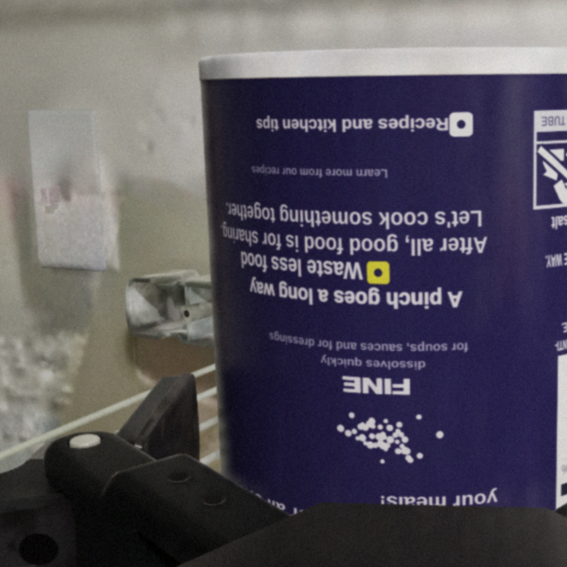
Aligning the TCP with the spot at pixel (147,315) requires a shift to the left.
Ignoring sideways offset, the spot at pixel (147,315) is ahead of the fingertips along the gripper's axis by 0.356 m.
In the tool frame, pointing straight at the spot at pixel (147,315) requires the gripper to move down.
